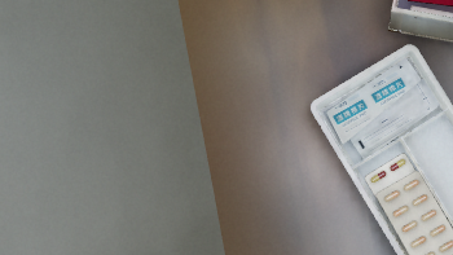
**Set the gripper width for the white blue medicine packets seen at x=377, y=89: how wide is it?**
0.04 m

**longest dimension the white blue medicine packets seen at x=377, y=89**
0.12 m

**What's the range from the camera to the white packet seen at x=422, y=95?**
1.63 m

